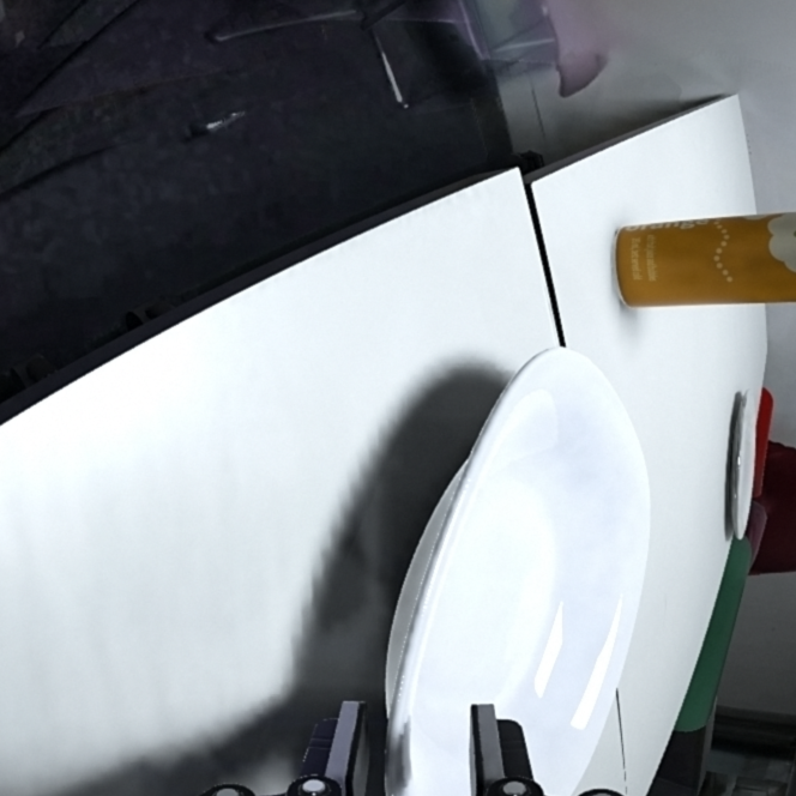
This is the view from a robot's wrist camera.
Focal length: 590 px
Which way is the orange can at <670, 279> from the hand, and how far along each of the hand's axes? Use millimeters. 154mm right, 159mm up and 205mm forward, relative to the hand.
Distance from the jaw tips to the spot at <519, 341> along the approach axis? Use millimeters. 121mm ahead.
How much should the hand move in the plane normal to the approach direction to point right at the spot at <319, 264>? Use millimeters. 29mm left and 134mm up to line up with the spot at <319, 264>.
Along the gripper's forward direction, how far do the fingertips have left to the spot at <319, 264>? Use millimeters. 22mm along the approach axis.
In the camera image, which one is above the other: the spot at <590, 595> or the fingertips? In the camera image, the spot at <590, 595> is above the fingertips.
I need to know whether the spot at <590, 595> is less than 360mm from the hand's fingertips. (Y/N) Y
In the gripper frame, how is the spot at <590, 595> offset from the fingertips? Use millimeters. In the end effector's own frame, reaching the spot at <590, 595> takes a move of 88mm right, 19mm down and 148mm forward.
